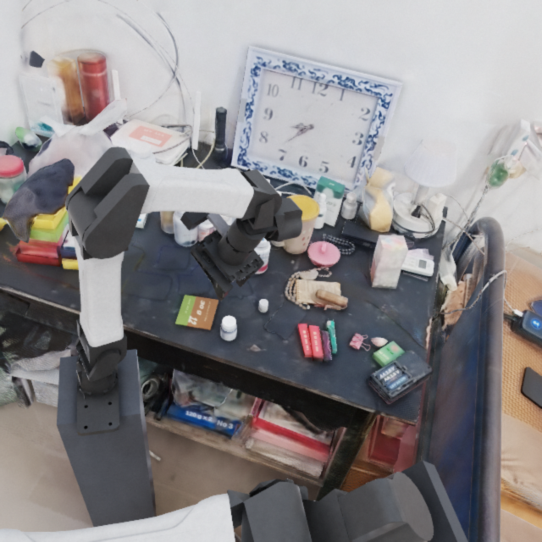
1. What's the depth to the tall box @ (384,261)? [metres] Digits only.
1.20
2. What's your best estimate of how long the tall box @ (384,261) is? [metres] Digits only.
0.12
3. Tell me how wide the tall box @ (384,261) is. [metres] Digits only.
0.07
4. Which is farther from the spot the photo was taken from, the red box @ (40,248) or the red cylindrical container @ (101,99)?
red cylindrical container
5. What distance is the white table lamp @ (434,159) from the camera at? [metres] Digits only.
1.24
